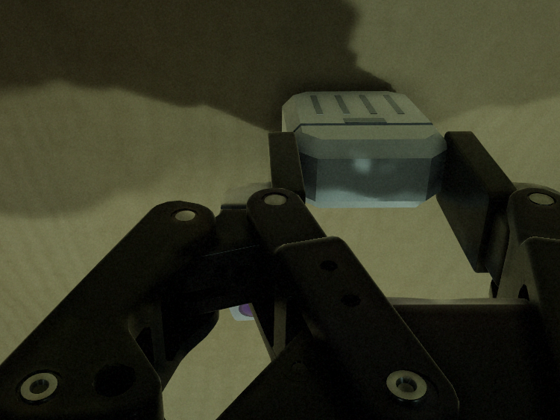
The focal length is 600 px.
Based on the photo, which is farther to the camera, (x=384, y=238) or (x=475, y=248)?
(x=384, y=238)

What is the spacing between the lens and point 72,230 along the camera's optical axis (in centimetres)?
25.2

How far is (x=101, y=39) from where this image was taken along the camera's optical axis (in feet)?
0.618

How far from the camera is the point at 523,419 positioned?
0.082 meters

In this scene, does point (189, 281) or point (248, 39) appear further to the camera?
point (248, 39)

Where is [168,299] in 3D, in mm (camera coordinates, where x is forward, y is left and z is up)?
(127, 24, -19)

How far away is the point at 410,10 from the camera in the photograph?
186 millimetres

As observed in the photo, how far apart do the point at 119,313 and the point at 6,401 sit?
0.021m

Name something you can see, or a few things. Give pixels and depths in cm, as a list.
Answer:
- white earbud case (400, 164): 16.1 cm

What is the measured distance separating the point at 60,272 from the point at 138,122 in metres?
0.097

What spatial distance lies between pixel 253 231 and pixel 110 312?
0.131 ft

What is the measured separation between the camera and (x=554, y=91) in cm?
21.1

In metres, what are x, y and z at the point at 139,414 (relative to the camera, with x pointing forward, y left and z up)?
(0.079, 0.018, -0.027)

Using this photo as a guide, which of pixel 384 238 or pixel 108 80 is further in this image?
pixel 384 238

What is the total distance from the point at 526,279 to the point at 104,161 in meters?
0.164

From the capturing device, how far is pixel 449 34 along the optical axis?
0.193 meters

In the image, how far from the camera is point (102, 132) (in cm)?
21.5

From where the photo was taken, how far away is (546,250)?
105 millimetres
